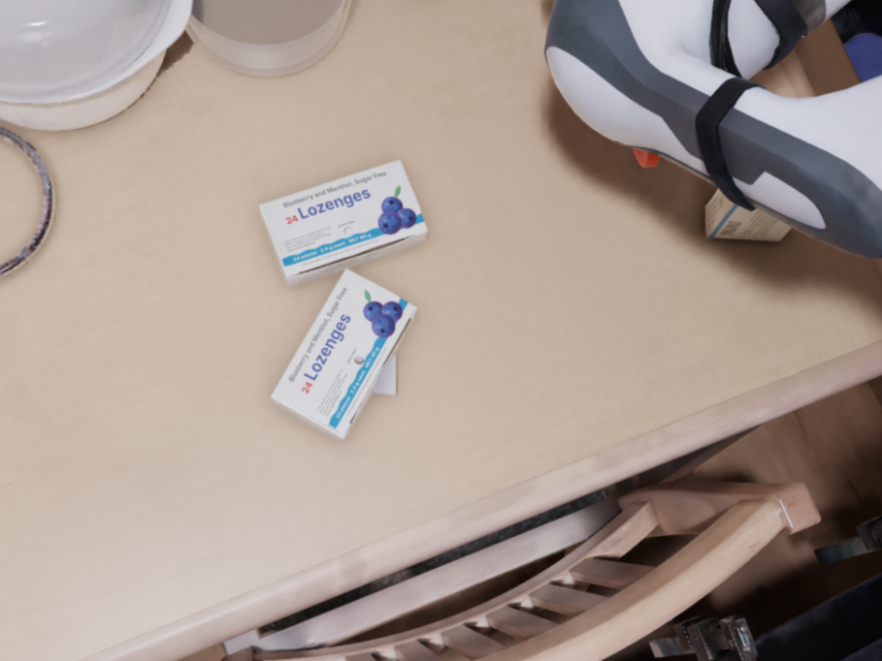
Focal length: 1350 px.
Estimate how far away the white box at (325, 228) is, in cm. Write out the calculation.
True size ≈ 12.1 cm
Edges: (271, 247), (416, 199)
Size in pixels = √((416 - 271)² + (247 - 199)²) = 153 px
Depth = focal length × true size / size in pixels = 1350 × 12.1 / 153 = 106.8 cm
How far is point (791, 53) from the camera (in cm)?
119.1
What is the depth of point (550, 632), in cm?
101.8
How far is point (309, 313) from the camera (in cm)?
108.3
